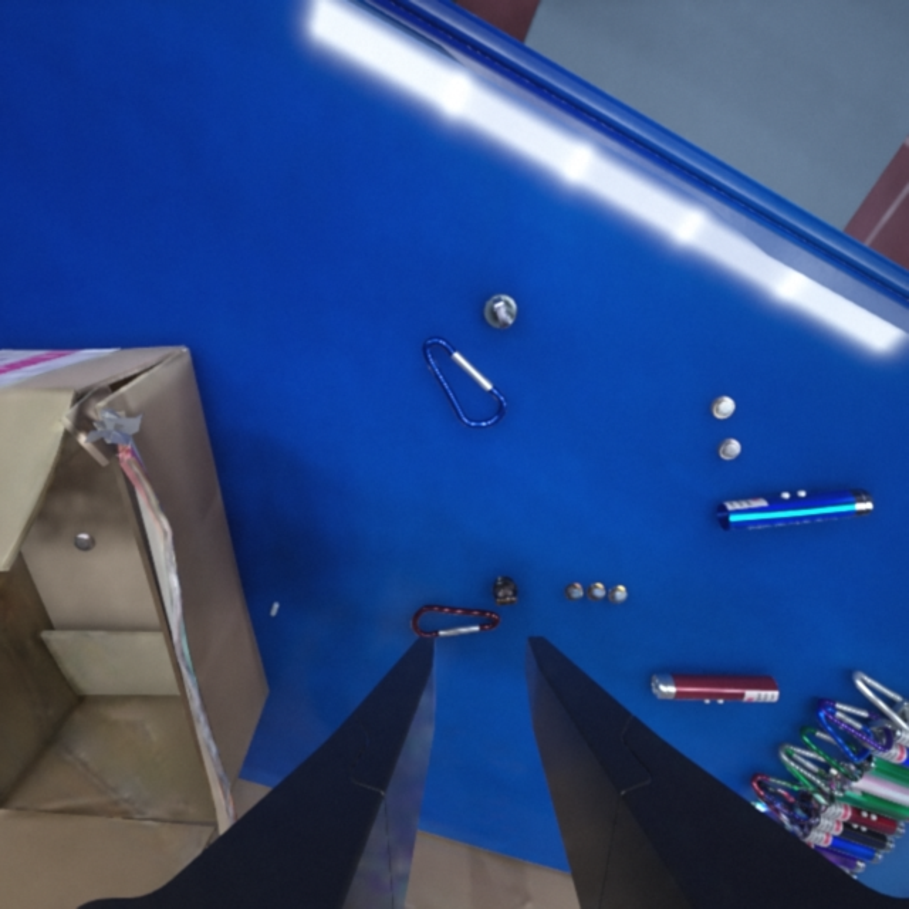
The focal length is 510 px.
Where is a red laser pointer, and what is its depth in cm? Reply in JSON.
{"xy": [689, 683], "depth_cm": 26.9}
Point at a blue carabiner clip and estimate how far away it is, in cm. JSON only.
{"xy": [441, 378], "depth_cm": 20.9}
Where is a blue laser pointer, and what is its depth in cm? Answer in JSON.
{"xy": [813, 509], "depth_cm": 22.3}
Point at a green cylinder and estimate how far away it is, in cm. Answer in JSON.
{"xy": [885, 766], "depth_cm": 29.4}
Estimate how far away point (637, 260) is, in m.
0.194
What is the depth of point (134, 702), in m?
0.276
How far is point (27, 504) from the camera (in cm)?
13.1
